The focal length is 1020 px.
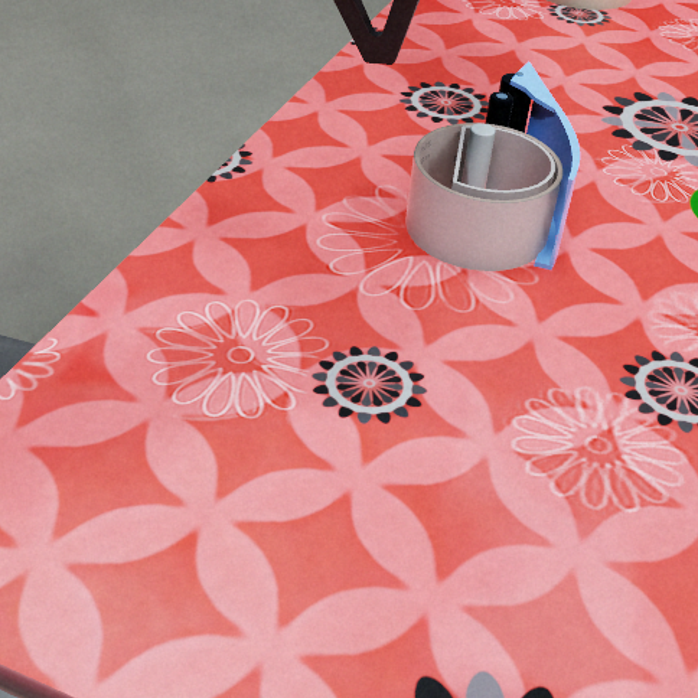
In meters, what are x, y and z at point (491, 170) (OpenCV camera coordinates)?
(0.085, -0.106, 0.598)

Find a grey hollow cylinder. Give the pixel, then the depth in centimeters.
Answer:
[489, 230], 53.6 centimeters

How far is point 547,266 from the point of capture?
559 mm

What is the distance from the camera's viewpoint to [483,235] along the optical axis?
53.9 cm

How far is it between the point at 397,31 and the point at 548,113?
0.182m

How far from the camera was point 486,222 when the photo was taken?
0.533m

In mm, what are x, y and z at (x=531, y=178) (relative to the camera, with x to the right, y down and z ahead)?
(106, -99, 583)

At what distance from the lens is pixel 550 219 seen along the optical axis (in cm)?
55.7

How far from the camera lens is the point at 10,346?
4.250 ft

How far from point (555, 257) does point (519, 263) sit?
0.021m

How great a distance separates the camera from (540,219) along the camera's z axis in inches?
21.42

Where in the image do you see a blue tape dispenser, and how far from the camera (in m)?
(512,170), 0.592 m

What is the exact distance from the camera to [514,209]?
0.529m

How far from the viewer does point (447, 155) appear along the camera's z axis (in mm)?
592
